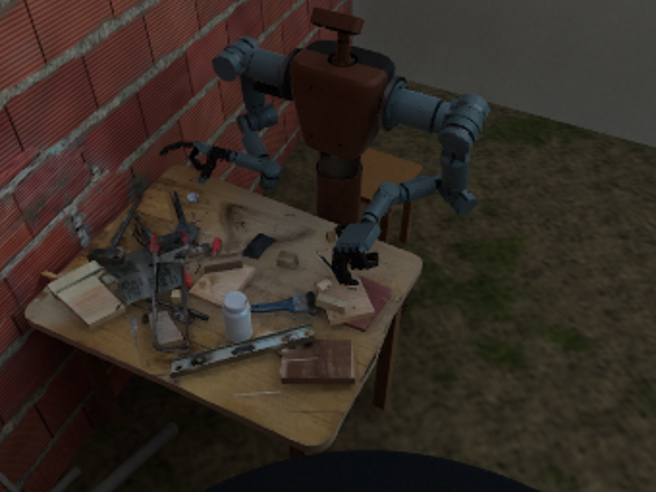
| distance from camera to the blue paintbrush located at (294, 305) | 1.91 m |
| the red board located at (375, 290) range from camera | 1.96 m |
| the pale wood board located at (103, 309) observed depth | 1.86 m |
